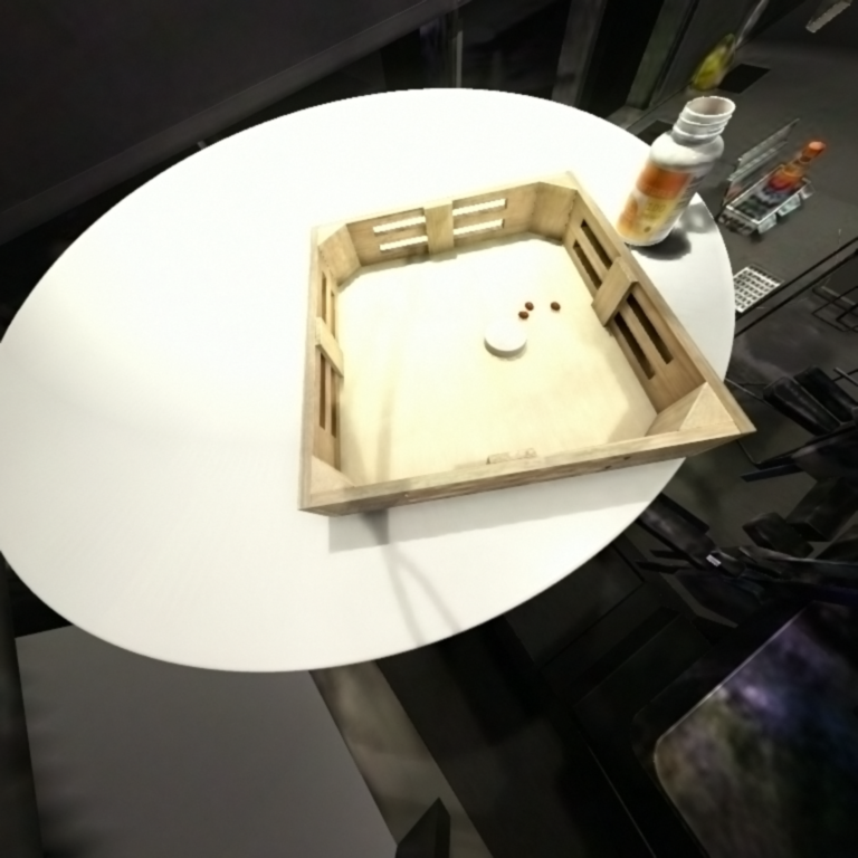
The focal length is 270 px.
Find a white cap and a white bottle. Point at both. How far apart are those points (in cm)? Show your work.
White cap: pixel (496, 341), depth ≈ 25.2 cm
White bottle: pixel (692, 163), depth ≈ 23.1 cm
Offset across the image ≈ 21.6 cm
Depth offset = 25.2 − 23.1 = 2.1 cm
Distance = √(offset across the image² + depth offset²) = √(21.6² + 2.1²) = 21.7 cm
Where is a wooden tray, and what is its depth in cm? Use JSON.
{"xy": [442, 436], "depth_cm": 23.1}
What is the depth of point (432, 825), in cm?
80.6
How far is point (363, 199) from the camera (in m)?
0.394
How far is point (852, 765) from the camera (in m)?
0.163
